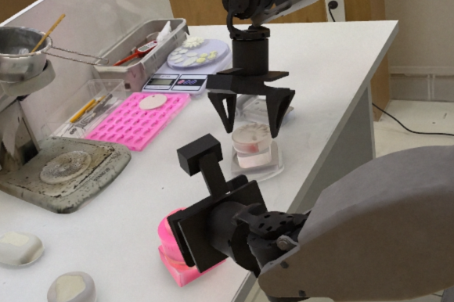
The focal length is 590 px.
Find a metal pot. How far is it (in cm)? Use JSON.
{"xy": [6, 52], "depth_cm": 105.1}
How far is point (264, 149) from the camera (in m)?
0.961
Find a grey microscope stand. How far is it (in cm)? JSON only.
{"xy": [58, 162], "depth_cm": 114.3}
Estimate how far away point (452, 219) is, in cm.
41.4
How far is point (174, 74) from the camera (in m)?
1.334
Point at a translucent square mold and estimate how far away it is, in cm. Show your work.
Position in the image: (253, 160)
Edge pixels: (238, 160), (270, 154)
Size in pixels = √((270 - 238)² + (160 - 154)²) = 33 px
Real size ≈ 5.3 cm
Distance from the camera = focal length · real size / size in pixels = 590 · 5.3 / 33 = 94.8 cm
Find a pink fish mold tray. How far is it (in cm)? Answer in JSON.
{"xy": [127, 118], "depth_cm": 124.5}
